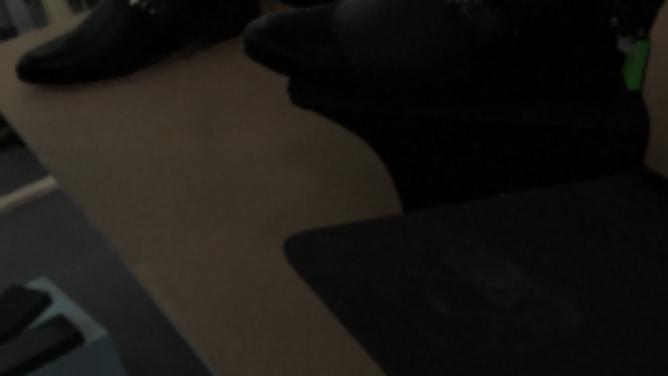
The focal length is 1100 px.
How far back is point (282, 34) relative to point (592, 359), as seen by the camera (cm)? 27.8 cm
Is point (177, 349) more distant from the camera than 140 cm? yes
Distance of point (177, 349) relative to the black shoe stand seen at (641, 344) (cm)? 185.7 cm
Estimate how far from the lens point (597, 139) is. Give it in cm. 74.5 cm
